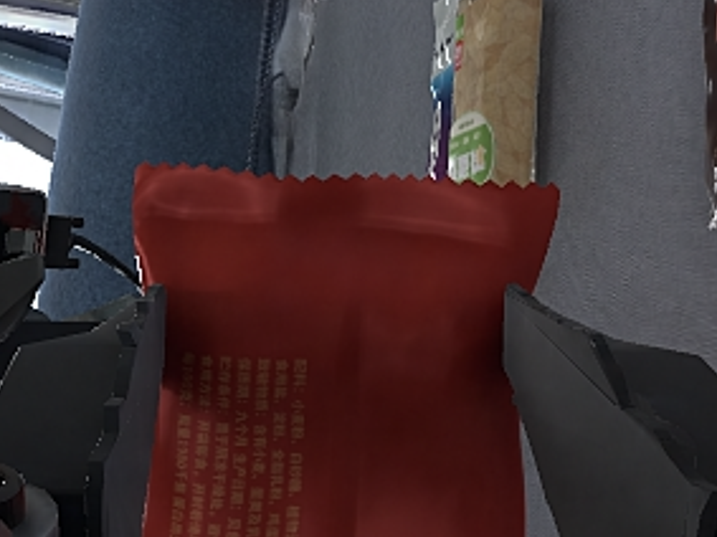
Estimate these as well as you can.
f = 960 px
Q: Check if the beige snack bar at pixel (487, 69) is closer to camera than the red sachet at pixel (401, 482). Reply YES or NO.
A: NO.
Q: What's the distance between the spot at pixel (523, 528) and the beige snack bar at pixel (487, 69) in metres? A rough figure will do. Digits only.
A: 0.31
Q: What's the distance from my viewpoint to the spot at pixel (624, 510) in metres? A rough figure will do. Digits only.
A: 0.09
